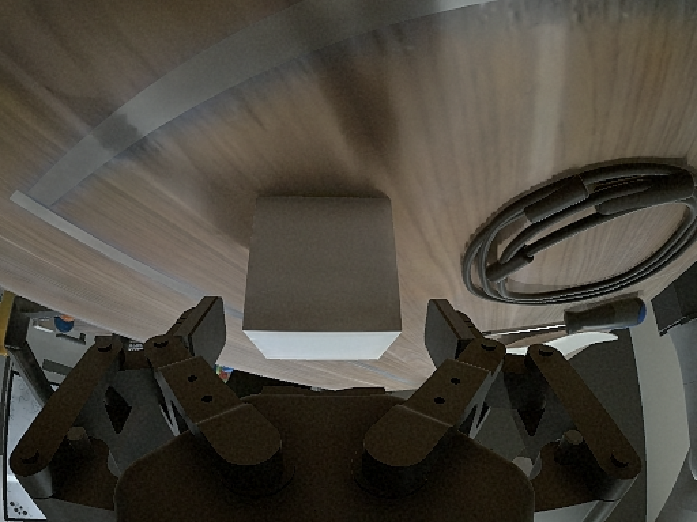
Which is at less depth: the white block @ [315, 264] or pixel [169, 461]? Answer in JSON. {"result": "pixel [169, 461]"}
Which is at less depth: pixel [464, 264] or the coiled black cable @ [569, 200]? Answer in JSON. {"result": "coiled black cable @ [569, 200]"}
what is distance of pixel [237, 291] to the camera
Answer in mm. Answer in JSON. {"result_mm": 279}
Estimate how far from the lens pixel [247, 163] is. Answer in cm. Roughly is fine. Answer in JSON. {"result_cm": 14}
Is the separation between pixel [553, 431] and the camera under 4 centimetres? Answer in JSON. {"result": false}
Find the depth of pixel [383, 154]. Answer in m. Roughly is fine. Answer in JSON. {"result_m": 0.14}
